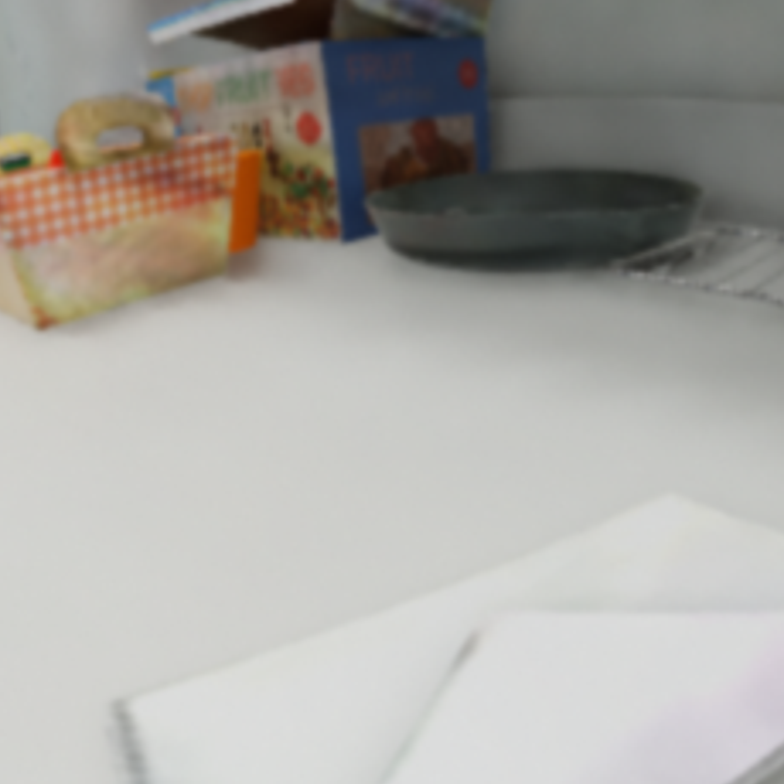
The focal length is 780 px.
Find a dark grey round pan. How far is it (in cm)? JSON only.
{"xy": [656, 213], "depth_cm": 43.8}
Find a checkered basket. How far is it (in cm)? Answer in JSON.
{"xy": [110, 216], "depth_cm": 44.7}
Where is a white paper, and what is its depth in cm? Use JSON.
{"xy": [581, 693], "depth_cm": 13.4}
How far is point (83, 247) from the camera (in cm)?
44.3
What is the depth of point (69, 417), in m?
0.31
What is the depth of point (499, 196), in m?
0.64
